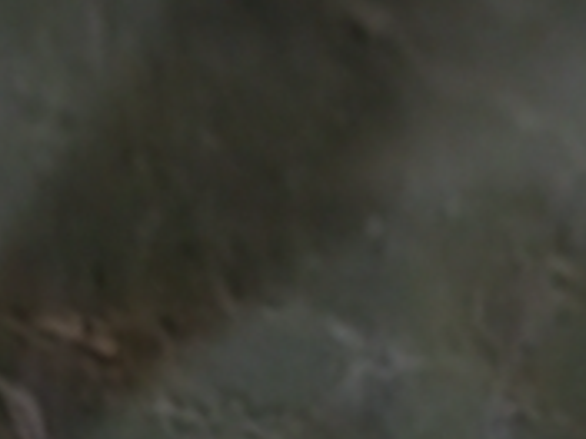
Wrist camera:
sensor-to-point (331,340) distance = 9.1 centimetres
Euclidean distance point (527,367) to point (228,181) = 3.0 centimetres
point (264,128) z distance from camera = 8.5 centimetres
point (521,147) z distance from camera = 8.9 centimetres
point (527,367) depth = 9.4 centimetres
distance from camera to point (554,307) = 9.3 centimetres
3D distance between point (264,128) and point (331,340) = 1.9 centimetres
